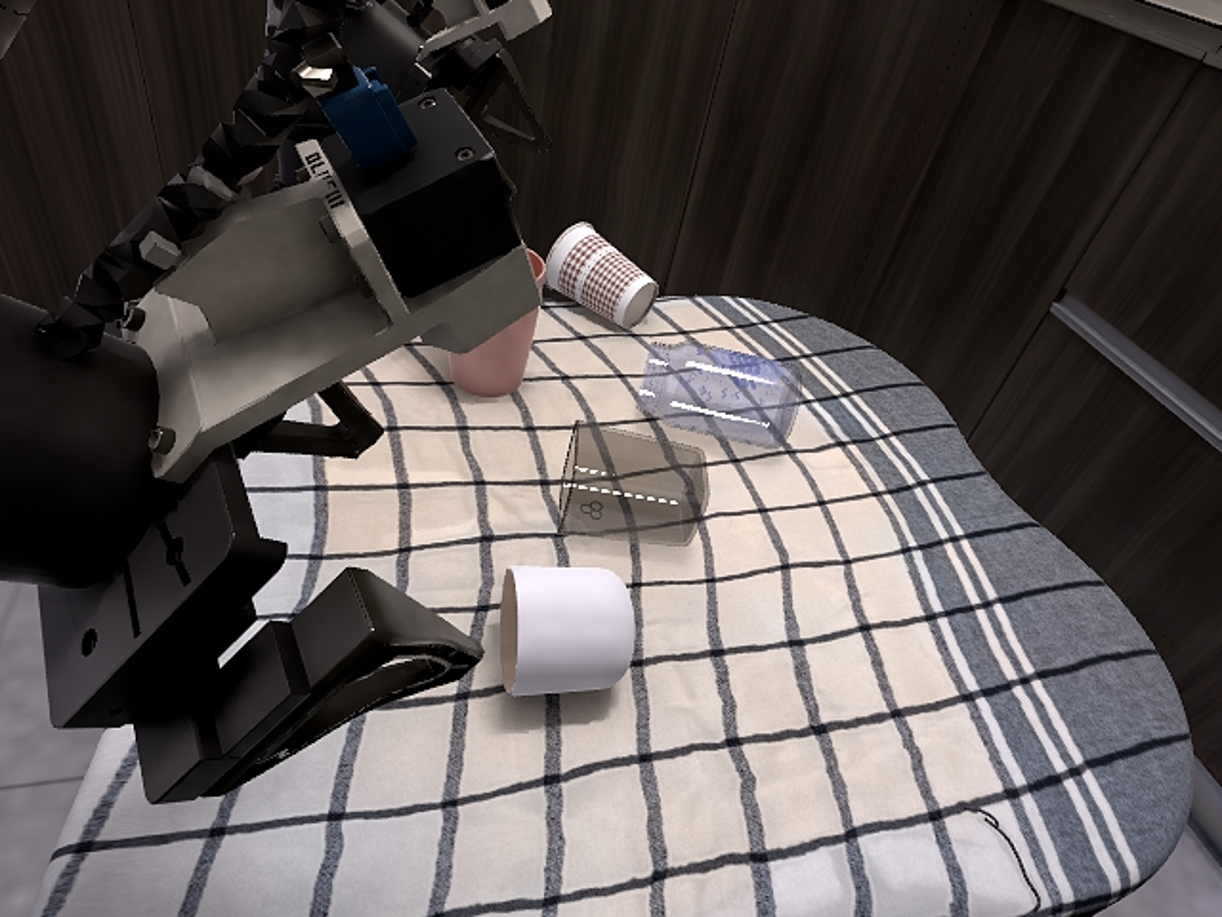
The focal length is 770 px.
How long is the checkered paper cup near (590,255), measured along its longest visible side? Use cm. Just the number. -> 11
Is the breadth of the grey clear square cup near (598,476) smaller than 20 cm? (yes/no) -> Yes.
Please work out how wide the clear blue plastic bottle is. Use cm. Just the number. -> 7
